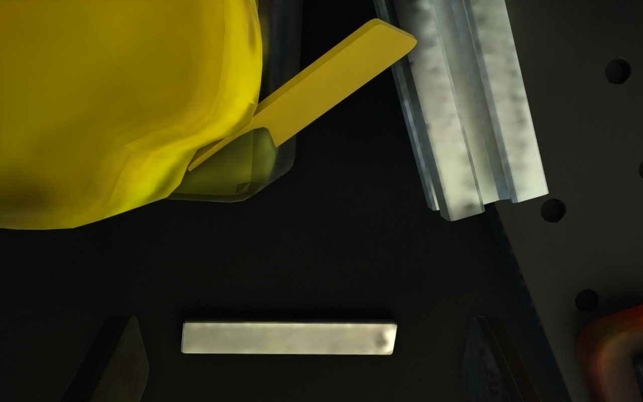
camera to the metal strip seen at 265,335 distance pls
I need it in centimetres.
12.9 cm

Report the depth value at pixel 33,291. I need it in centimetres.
13.1 cm

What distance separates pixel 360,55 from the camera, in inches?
2.6 in

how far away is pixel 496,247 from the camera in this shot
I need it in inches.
5.1 in

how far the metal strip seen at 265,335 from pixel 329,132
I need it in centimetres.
5.7 cm

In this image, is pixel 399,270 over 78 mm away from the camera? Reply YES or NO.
YES

